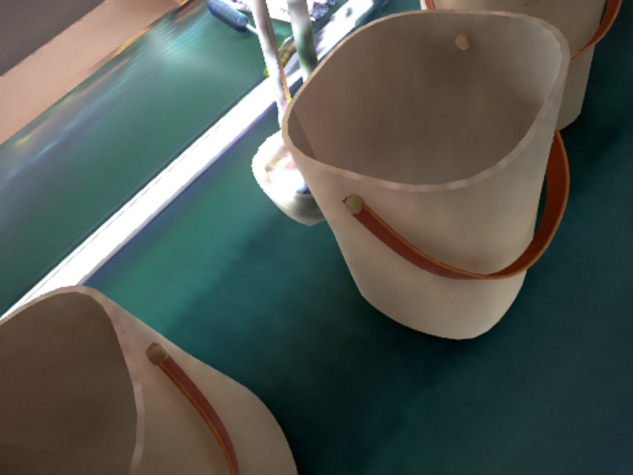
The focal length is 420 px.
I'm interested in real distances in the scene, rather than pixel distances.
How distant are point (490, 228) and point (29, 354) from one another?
201 mm

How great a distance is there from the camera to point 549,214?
20.2cm

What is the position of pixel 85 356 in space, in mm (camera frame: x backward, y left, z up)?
(-202, 110, -57)

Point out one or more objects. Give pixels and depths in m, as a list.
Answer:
- beige container (423, 165): 0.284 m

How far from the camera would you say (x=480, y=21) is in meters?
0.188

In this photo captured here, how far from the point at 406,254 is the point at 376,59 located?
0.110 metres

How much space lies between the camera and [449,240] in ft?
0.539

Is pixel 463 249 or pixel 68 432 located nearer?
pixel 463 249

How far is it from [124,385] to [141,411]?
0.116 m

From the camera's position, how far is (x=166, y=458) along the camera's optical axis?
13.0 centimetres

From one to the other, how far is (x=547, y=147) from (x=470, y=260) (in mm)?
54

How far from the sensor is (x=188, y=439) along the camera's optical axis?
5.70 inches

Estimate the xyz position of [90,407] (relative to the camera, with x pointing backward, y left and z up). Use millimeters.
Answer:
(-223, 119, -90)

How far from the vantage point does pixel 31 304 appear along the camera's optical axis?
0.555 ft

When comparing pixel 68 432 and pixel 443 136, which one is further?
pixel 443 136

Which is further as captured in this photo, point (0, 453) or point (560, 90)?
point (0, 453)

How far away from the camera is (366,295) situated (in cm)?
26.8

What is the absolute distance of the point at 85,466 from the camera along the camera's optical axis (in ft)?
0.756
